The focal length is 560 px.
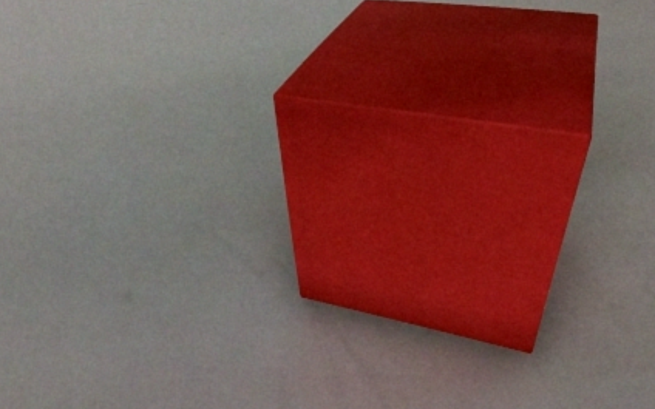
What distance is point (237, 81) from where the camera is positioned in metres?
0.220

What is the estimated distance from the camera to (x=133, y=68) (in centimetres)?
23.6

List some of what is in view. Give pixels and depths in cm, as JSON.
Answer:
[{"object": "red cube", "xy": [405, 164], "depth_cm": 9.4}]

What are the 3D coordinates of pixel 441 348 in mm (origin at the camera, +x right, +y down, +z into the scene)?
(23, 29, 113)

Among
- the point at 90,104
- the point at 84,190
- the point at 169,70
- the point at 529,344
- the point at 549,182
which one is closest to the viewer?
the point at 549,182

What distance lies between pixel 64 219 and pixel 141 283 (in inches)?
1.53

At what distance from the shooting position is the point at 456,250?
0.101 metres

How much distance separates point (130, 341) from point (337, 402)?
1.85 inches

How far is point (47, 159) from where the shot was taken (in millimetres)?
181

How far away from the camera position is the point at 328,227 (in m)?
0.109

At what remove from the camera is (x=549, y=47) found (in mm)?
105

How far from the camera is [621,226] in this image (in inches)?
5.50

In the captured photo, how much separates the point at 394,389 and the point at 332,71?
0.060 m

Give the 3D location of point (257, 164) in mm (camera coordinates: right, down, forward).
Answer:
(-21, -12, 172)

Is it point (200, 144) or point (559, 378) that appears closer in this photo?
point (559, 378)

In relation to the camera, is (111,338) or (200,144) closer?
(111,338)

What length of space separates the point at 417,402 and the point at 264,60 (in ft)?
0.551

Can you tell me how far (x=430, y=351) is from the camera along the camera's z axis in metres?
0.113
